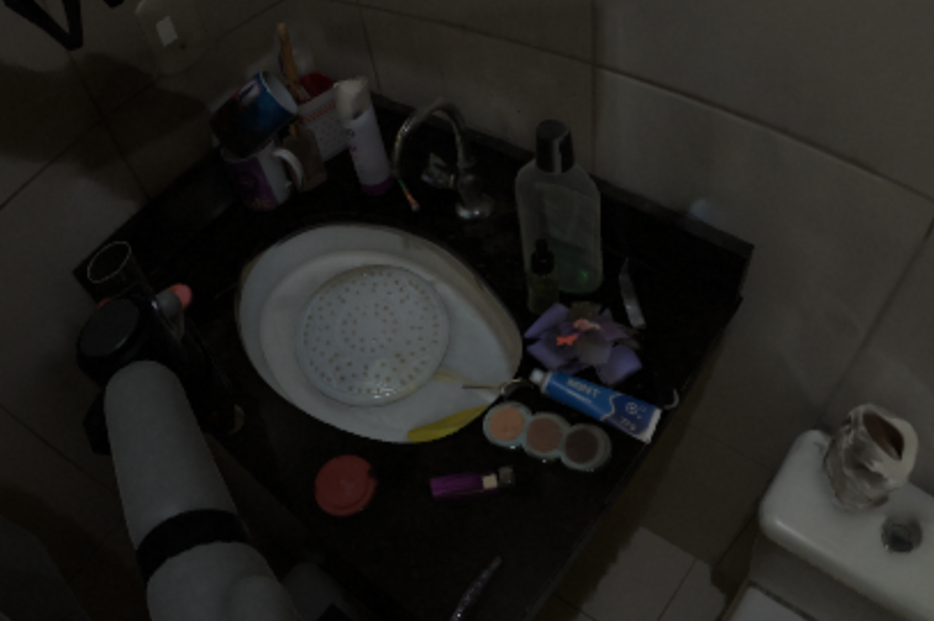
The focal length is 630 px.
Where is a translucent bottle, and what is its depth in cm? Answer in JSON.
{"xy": [539, 210], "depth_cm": 61.3}
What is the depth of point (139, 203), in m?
0.71
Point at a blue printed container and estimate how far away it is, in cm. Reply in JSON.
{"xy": [263, 116], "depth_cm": 70.4}
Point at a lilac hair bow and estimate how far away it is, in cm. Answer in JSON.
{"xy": [571, 330], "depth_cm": 63.9}
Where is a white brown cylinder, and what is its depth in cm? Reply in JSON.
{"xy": [850, 470], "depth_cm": 61.0}
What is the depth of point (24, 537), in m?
0.44
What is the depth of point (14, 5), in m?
0.31
